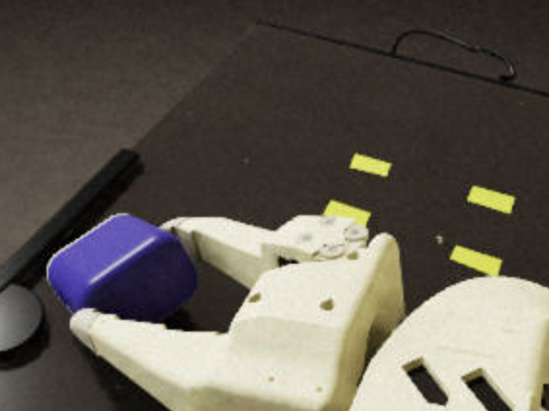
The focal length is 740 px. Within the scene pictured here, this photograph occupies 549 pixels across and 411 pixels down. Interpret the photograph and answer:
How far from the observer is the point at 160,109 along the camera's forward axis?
5.806 feet

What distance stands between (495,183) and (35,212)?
3.905 feet

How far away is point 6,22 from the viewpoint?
2.040 m

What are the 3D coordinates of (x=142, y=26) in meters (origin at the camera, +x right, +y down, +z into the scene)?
(-0.374, -0.509, 2.099)

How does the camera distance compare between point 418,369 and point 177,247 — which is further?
point 177,247

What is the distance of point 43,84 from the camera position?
5.921 feet

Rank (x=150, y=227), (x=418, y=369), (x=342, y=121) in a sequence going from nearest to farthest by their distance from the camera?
(x=418, y=369), (x=150, y=227), (x=342, y=121)

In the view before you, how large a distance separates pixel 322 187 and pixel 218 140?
64mm

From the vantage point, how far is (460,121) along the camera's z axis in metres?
0.439

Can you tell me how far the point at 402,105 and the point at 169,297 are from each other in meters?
0.238

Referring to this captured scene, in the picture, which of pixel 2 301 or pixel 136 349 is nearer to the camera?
pixel 136 349

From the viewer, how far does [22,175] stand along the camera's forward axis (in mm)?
1517

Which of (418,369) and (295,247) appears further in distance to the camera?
(295,247)

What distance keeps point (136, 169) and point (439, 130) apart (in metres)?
0.172

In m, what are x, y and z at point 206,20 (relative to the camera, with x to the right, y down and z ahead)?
(-0.198, -0.537, 2.165)

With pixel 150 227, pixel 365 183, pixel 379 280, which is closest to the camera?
pixel 379 280

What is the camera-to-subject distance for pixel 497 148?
421 millimetres

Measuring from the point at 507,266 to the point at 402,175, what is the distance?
0.074 m

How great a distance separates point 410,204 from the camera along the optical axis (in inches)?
14.68

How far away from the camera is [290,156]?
39.4 cm

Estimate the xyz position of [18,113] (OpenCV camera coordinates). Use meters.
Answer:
(-0.598, -0.216, 1.694)

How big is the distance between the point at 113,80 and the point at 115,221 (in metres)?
1.639

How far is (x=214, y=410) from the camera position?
0.195 m
